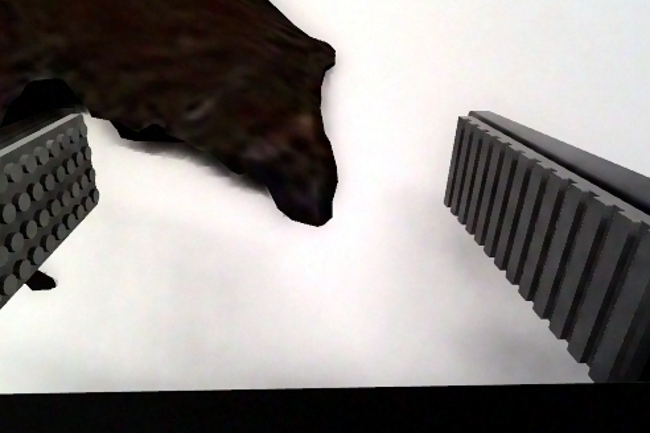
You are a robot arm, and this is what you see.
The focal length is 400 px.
Q: I'd like the distance from the camera to the surface at x=233, y=5.
1) 3 inches 2) 2 inches 3) 6 inches 4) 1 inch
A: 3
Q: Do I correct left or right to get aligned with the surface at x=233, y=5?
1) left 2) right
A: 1
Q: Fingertips to the surface at x=0, y=100: how far?
A: 4 inches
